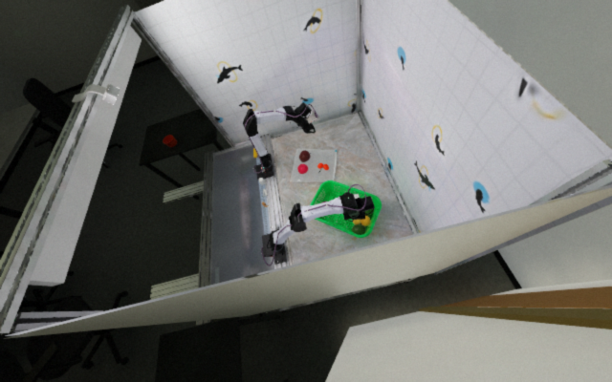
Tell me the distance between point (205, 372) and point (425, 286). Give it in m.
1.58
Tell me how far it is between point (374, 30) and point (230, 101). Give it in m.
0.94
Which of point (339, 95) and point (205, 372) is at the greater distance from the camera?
point (339, 95)
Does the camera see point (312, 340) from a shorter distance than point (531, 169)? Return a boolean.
False
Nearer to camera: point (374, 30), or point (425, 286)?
point (374, 30)
